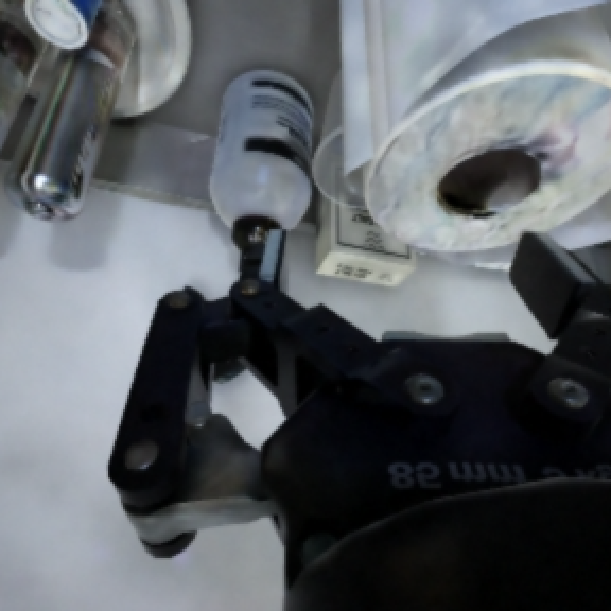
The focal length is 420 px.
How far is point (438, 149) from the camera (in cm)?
15.9
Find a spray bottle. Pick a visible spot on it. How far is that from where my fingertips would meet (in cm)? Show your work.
Where the fingertips would meet: pixel (398, 233), depth ≈ 16.8 cm
Spray bottle: pixel (240, 194), depth ≈ 37.9 cm
Ahead = object depth - fingertip depth = 37.9 - 16.8 = 21.1 cm
Right of the fingertips ≈ -9.6 cm
Down from the fingertips ≈ -7.2 cm
Distance = √(ahead² + right² + down²) = √(21.1² + (-9.6)² + (-7.2)²) = 24.3 cm
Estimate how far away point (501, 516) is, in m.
0.042
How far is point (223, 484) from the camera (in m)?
0.077
